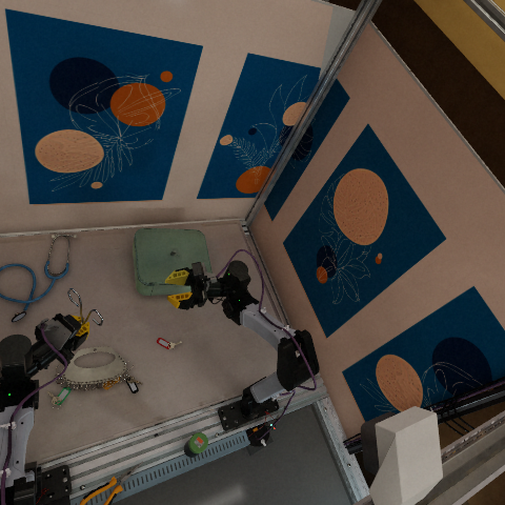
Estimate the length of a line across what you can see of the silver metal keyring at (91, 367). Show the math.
Physical size ≈ 11.2 cm
Edges: (91, 347), (91, 384)
Size in the image = 384 − 347 = 37 px
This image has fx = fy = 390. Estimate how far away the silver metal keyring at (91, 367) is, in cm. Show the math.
Depth = focal length × physical size / size in the image = 390 × 11.2 / 37 = 118.1 cm
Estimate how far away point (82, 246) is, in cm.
135.9
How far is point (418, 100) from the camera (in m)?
0.992
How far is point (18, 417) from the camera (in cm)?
74.9
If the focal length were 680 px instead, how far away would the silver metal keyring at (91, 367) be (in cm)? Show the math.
Depth = focal length × physical size / size in the image = 680 × 11.2 / 37 = 205.8 cm
